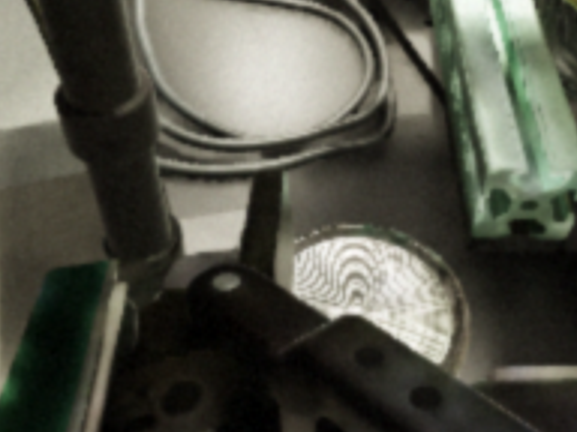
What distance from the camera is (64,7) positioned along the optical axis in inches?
7.71

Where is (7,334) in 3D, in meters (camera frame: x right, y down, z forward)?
(-0.484, 0.198, 1.419)

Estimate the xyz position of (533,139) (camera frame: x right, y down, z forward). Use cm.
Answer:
(9.7, -3.1, 29.9)

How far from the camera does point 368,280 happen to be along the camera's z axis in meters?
0.23

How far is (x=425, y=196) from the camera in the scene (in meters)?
0.33

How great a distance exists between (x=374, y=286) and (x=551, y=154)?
0.10m

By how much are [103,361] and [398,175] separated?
255 millimetres

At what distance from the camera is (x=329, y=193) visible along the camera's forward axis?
33.5 centimetres

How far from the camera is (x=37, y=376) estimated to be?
0.309 ft

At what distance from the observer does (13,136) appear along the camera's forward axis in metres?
1.73

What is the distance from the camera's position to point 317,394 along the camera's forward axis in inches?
3.62

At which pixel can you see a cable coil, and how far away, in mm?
[226, 145], 337 mm

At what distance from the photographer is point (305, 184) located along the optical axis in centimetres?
33.8

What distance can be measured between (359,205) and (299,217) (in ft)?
0.09

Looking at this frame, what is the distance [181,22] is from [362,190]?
0.15 m
